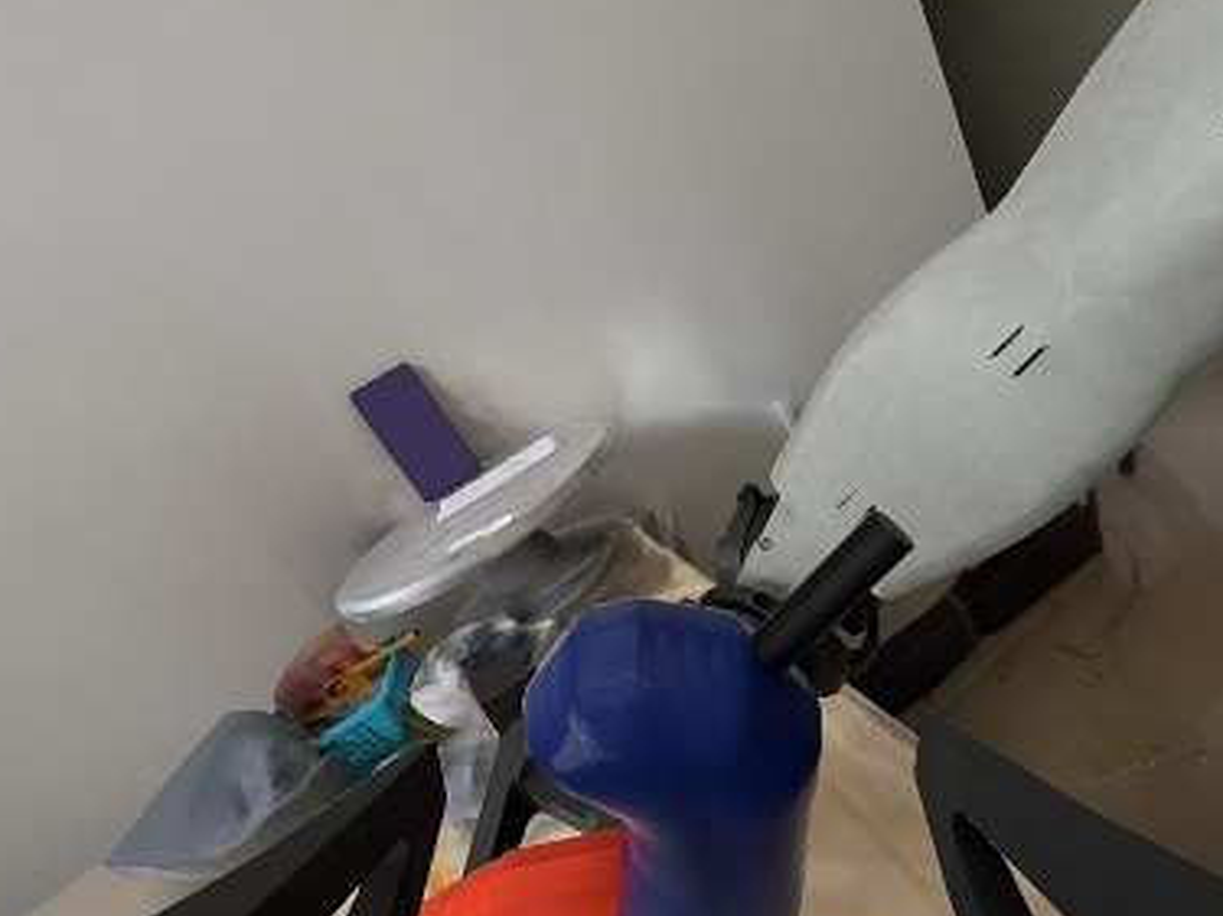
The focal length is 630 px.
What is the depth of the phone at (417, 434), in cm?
79.8
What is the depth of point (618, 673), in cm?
8.6
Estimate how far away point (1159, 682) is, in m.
1.12
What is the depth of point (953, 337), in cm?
20.1
